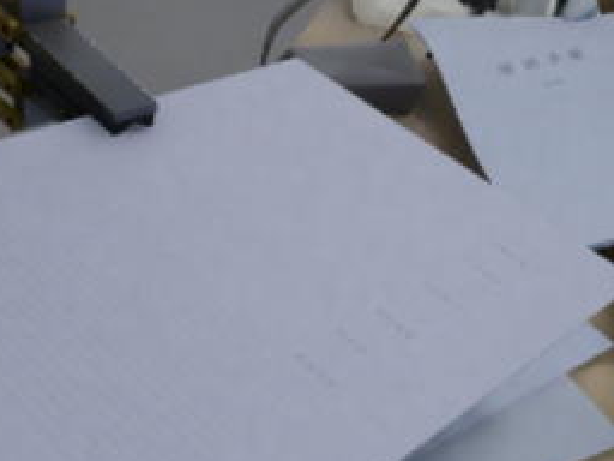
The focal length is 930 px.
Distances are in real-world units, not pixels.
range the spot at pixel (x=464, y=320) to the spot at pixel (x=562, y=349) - 18.1 centimeters
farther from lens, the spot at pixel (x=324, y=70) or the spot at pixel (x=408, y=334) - The spot at pixel (x=324, y=70)
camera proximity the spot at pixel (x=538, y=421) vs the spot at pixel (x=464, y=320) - The spot at pixel (x=464, y=320)
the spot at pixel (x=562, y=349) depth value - 50.1 centimeters
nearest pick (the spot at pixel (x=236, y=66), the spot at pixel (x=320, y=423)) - The spot at pixel (x=320, y=423)
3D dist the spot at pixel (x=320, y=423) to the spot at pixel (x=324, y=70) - 42.5 centimeters
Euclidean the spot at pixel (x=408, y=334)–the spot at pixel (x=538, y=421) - 16.1 centimeters
